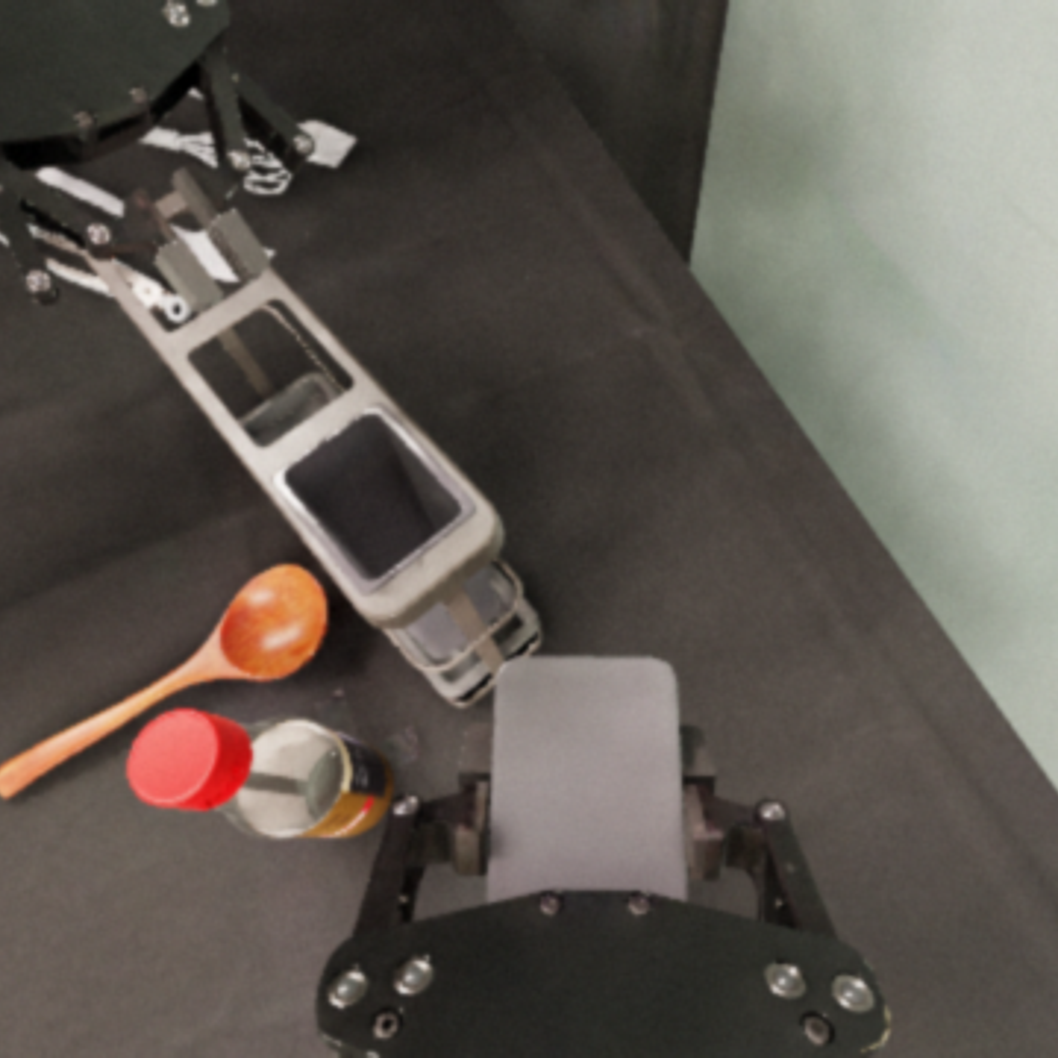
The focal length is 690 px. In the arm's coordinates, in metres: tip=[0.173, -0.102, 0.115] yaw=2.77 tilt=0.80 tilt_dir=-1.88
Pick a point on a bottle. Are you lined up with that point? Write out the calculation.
Bottle: at (233, 762)
Where the gripper would land, going straight down: (590, 797)
Error right in the picture ≈ -0.111 m
Error up in the picture ≈ 0.003 m
Picture right, in the arm's axes = (cos(yaw), sin(yaw)) = (cos(2.77), sin(2.77)) = (-0.932, 0.363)
Picture up, in the arm's axes = (-sin(yaw), cos(yaw)) = (-0.363, -0.932)
Move = error right × picture right + error up × picture up = -0.111 × (-0.932, 0.363) + 0.003 × (-0.363, -0.932) = (0.102, -0.043) m
New position = tip + move = (0.173, -0.102) + (0.102, -0.043) = (0.275, -0.145) m
Length of the move = √(0.102² + (-0.043)²) = 0.111 m
Lined up (within 0.02 m)? 0.111 ≥ 0.02, so no
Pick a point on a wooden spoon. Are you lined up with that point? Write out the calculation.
Wooden spoon: at (263, 627)
Where the gripper would land, going straight down: (590, 797)
Error right in the picture ≈ -0.187 m
Error up in the picture ≈ 0.090 m
Picture right, in the arm's axes = (cos(yaw), sin(yaw)) = (cos(2.77), sin(2.77)) = (-0.932, 0.363)
Picture up, in the arm's axes = (-sin(yaw), cos(yaw)) = (-0.363, -0.932)
Move = error right × picture right + error up × picture up = -0.187 × (-0.932, 0.363) + 0.090 × (-0.363, -0.932) = (0.142, -0.152) m
New position = tip + move = (0.173, -0.102) + (0.142, -0.152) = (0.315, -0.254) m
Length of the move = √(0.142² + (-0.152)²) = 0.208 m
Lined up (within 0.02 m)? 0.208 ≥ 0.02, so no
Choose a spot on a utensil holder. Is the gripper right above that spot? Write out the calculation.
Utensil holder: at (477, 539)
Where the gripper would land, going straight down: (590, 797)
Error right in the picture ≈ -0.038 m
Error up in the picture ≈ 0.079 m
Picture right, in the arm's axes = (cos(yaw), sin(yaw)) = (cos(2.77), sin(2.77)) = (-0.932, 0.363)
Picture up, in the arm's axes = (-sin(yaw), cos(yaw)) = (-0.363, -0.932)
Move = error right × picture right + error up × picture up = -0.038 × (-0.932, 0.363) + 0.079 × (-0.363, -0.932) = (0.007, -0.087) m
New position = tip + move = (0.173, -0.102) + (0.007, -0.087) = (0.180, -0.189) m
Length of the move = √(0.007² + (-0.087)²) = 0.087 m
Lined up (within 0.02 m)? 0.087 ≥ 0.02, so no
